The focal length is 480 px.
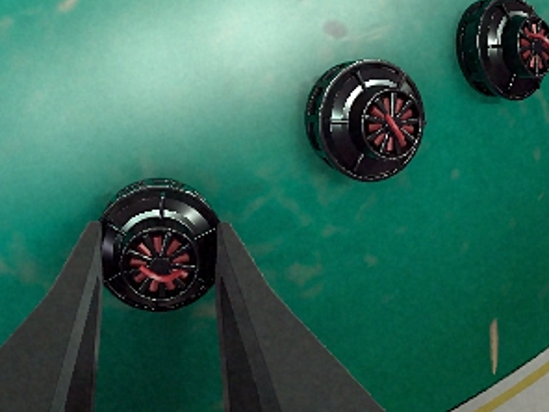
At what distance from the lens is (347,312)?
0.182 m

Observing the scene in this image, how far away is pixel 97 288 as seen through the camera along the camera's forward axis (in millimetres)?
122

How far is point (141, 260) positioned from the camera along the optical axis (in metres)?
0.121

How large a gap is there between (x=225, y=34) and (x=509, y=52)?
0.100 metres

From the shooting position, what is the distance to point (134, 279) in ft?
0.414

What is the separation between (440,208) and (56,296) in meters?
0.144

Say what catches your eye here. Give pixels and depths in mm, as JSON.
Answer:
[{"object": "black round housing", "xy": [154, 245], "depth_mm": 122}]

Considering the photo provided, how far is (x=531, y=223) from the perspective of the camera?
0.654 feet

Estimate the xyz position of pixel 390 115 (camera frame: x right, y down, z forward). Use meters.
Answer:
(0.034, -0.025, 0.133)

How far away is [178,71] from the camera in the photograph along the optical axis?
0.469ft

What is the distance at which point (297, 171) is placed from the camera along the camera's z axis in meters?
0.162

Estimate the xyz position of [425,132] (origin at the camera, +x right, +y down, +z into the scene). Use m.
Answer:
(0.057, -0.026, 0.172)

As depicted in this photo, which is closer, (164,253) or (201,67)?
(164,253)

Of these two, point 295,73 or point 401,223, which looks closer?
point 295,73

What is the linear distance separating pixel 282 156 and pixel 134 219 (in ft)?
0.184

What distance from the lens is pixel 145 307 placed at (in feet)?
0.447

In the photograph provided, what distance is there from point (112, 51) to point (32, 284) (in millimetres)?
84

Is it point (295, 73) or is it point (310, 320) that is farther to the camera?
point (310, 320)
